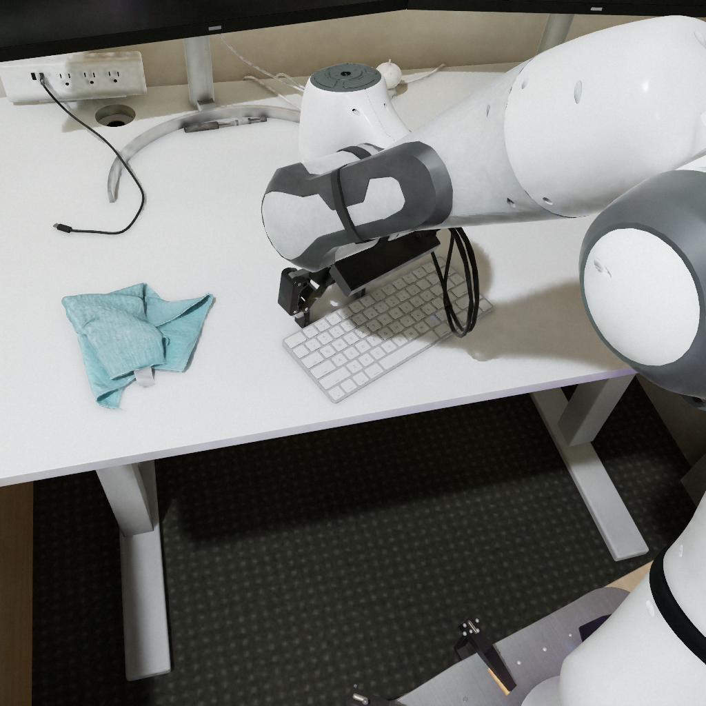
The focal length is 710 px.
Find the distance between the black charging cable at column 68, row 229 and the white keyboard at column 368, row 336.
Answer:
454 millimeters.
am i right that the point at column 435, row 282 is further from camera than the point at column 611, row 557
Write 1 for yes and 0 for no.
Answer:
0
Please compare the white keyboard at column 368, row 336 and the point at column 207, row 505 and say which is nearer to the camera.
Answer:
The white keyboard at column 368, row 336.
